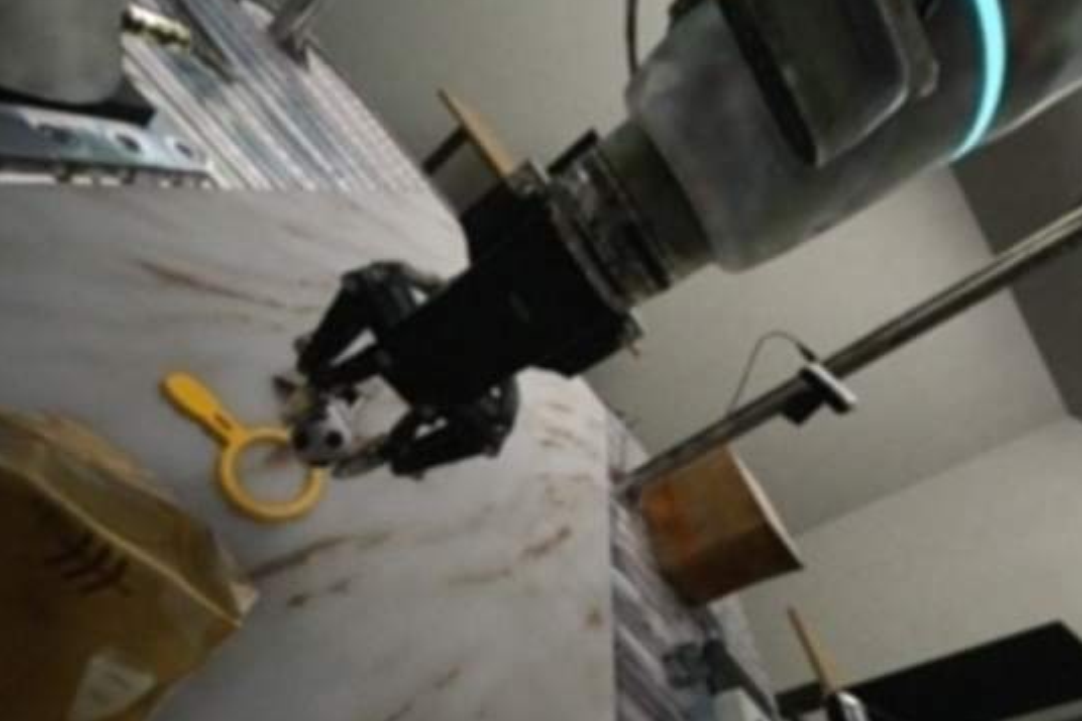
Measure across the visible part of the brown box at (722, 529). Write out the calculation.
Physical size ≈ 21.4 cm
Edges: (656, 565), (768, 505)
Size in pixels = √((768 − 656)² + (565 − 505)²) = 127 px
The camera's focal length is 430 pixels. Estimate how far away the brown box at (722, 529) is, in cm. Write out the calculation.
Distance = focal length × physical size / size in pixels = 430 × 21.4 / 127 = 72.5 cm
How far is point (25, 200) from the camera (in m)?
0.249
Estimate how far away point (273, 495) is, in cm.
26.8
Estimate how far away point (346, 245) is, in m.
0.503
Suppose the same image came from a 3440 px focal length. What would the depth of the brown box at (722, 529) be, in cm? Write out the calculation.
Distance = focal length × physical size / size in pixels = 3440 × 21.4 / 127 = 579.7 cm
